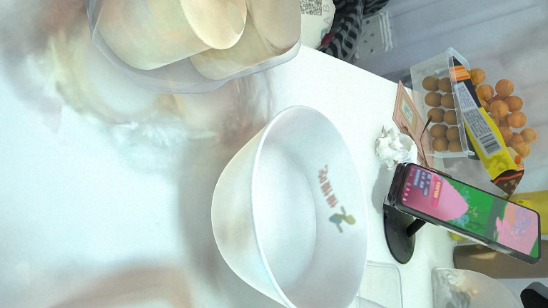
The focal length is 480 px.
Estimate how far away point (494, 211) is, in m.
0.556
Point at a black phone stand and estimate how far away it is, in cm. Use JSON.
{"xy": [397, 223], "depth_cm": 59.8}
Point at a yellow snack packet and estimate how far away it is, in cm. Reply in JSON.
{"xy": [485, 132], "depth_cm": 70.3}
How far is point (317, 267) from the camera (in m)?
0.367
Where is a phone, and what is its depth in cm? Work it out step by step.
Location: (428, 192)
Edge pixels: (400, 183), (540, 240)
Span in the image = √((540 - 400)² + (240 - 183)²) = 151 px
Physical span ≈ 16.5 cm
Depth = focal length × physical span / span in the image = 480 × 16.5 / 151 = 52.5 cm
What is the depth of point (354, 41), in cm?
83.5
